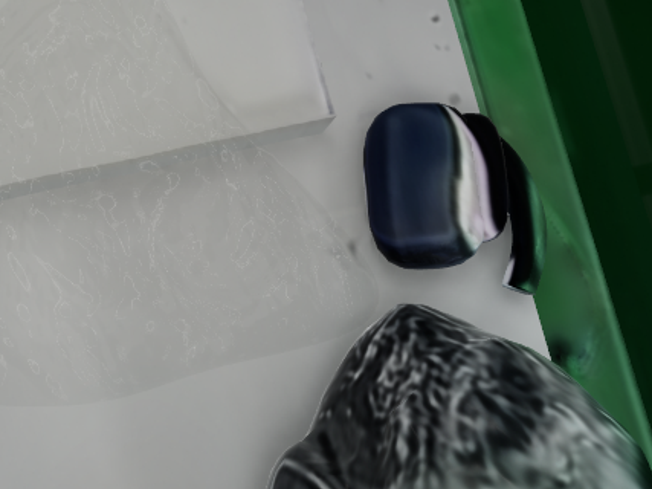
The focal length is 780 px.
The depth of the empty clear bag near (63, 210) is 0.261 meters.
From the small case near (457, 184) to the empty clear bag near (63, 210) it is 0.148 meters.
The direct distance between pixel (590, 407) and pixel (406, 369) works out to 0.060 meters.
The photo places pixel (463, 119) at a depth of 0.316 meters.
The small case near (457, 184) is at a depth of 0.308 meters.
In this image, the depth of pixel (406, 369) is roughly 0.264 meters.
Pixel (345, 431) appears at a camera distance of 0.266 meters.
